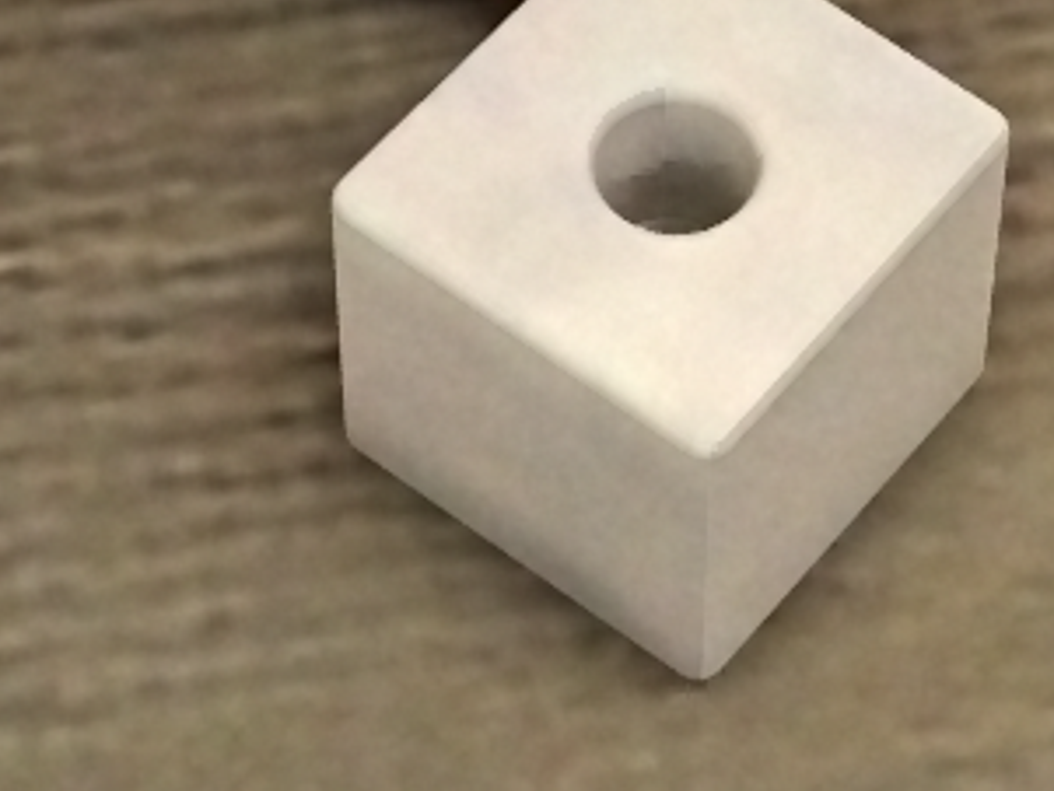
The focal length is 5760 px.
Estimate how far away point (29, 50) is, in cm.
37.9
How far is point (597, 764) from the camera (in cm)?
34.9
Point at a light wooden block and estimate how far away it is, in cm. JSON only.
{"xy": [747, 183], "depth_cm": 34.6}
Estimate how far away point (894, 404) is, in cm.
35.2
